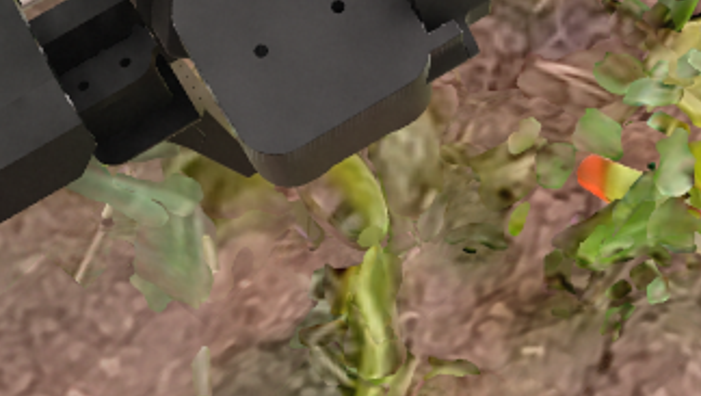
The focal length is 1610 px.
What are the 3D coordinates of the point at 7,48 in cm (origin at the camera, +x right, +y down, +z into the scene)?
(-8.6, -3.7, 40.4)

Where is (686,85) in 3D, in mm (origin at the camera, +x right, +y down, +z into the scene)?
(97, -32, 460)

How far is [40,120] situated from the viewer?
397 mm

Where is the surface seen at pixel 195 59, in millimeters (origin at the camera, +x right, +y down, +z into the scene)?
(-35, -31, 360)

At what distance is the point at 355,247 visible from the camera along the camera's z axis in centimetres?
50.5

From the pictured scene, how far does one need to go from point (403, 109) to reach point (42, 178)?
0.320 feet

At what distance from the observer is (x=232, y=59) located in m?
0.36

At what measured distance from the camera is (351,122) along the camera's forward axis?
358 millimetres

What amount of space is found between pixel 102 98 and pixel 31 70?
1.9 cm

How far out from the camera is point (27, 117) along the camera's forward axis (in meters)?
0.40

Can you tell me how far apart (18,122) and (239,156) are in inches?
3.64

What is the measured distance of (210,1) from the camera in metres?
0.36

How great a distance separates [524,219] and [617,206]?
0.03m

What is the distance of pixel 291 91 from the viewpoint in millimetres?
357

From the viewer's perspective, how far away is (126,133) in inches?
16.62

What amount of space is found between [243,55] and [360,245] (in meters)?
0.15

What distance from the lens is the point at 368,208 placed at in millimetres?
501
